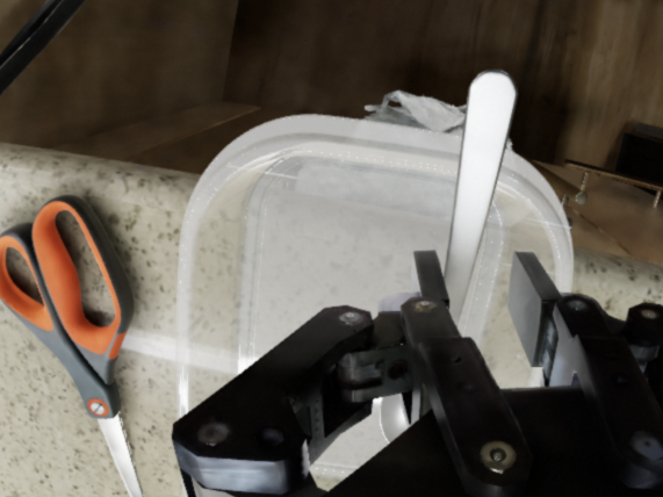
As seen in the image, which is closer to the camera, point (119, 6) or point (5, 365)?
point (5, 365)

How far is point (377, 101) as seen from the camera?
3.386 feet

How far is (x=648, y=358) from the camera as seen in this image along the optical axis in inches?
4.61

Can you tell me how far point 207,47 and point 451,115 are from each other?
0.605m

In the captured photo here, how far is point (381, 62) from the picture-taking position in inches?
39.64

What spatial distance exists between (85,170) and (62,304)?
2.49 inches

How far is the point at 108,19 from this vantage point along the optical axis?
447 millimetres

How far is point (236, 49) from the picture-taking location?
40.01 inches

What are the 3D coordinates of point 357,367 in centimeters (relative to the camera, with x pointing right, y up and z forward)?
(0.6, -2.8, 12.6)

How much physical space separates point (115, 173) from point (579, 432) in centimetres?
21.3

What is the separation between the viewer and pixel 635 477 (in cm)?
6.9

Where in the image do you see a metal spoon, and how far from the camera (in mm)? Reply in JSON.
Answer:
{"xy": [478, 161], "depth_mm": 148}

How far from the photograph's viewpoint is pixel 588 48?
962mm

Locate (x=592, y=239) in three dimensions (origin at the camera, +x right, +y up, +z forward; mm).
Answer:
(226, 7, 428)

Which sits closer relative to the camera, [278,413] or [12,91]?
[278,413]

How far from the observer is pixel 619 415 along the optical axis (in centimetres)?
8.0

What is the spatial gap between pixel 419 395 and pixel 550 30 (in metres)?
1.060

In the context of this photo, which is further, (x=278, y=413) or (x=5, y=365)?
(x=5, y=365)
